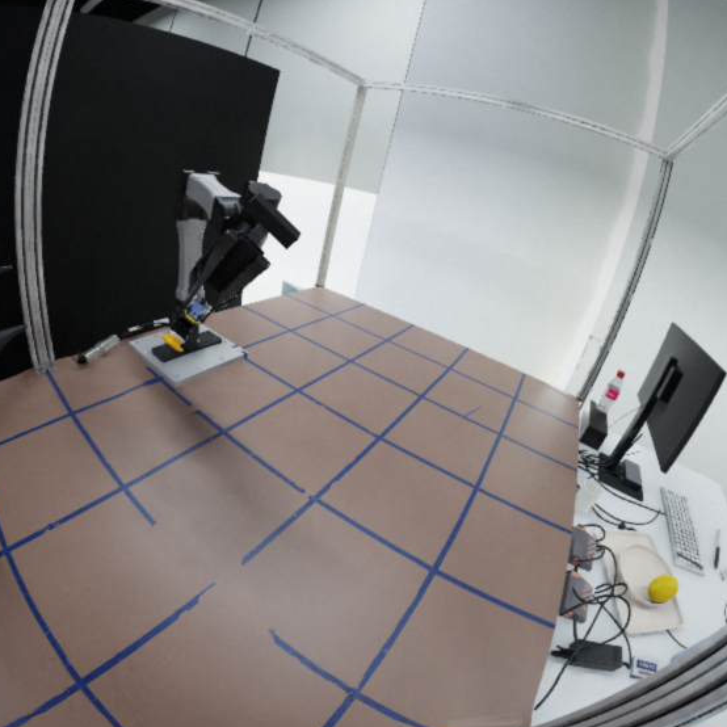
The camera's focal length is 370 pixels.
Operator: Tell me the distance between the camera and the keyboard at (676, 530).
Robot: ~0.731 metres
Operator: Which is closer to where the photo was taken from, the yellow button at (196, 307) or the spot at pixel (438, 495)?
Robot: the yellow button at (196, 307)
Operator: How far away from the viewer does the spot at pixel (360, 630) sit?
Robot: ~0.425 metres
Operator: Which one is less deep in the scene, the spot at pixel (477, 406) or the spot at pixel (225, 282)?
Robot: the spot at pixel (225, 282)
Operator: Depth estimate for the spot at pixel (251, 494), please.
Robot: ~0.600 metres
